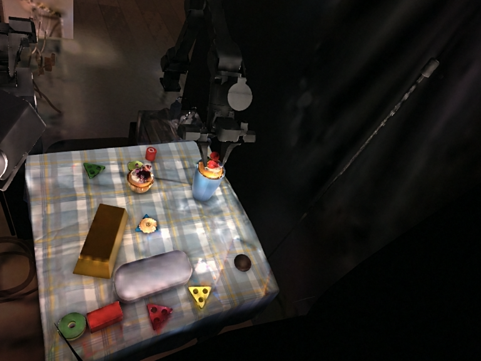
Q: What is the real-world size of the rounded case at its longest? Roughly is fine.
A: Tip to tip, the rounded case measures about 16 centimetres.
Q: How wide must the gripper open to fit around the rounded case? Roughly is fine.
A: The rounded case has a width of 8 centimetres.
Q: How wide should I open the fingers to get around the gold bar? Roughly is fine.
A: The real-world width of the gold bar is close to 8 centimetres.
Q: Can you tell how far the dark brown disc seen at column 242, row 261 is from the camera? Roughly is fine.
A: As far as I can tell, the dark brown disc seen at column 242, row 261 is 81 centimetres from the camera.
